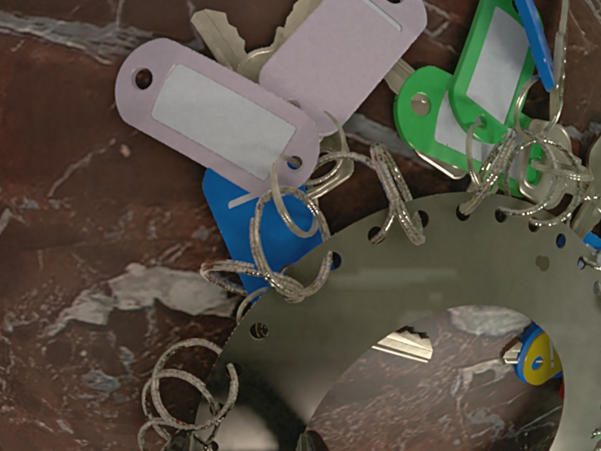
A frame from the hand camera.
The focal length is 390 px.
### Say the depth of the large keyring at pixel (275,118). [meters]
It's roughly 0.082 meters from the lens.

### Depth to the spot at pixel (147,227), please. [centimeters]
It's about 8.9 centimeters away.

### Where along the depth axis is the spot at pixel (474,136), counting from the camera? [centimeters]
It's about 8.9 centimeters away.

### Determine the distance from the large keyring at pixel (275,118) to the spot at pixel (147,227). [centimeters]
Close to 4.0 centimeters.

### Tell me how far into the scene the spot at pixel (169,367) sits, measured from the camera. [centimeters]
I'd estimate 9.6 centimeters.

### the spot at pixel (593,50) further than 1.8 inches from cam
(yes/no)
yes

